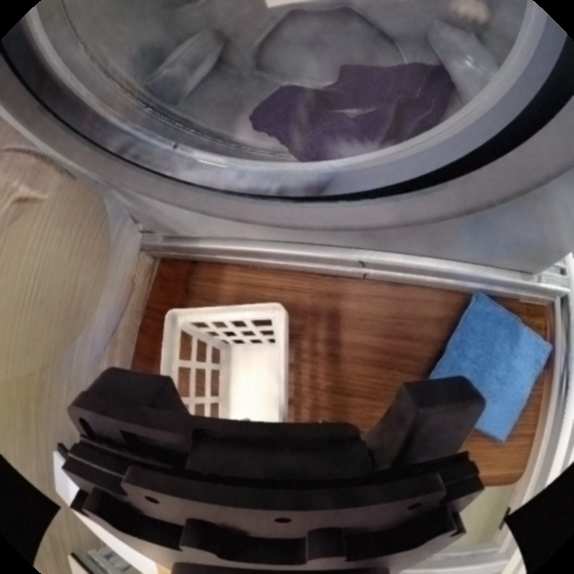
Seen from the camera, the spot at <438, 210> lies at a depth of 0.092 m.
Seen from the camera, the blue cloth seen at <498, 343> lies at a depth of 0.168 m.
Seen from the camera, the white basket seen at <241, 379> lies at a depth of 0.223 m.
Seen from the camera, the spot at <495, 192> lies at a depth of 0.069 m.
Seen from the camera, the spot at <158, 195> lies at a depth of 0.127 m.
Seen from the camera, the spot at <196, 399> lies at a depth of 0.198 m.
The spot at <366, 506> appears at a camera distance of 0.025 m.
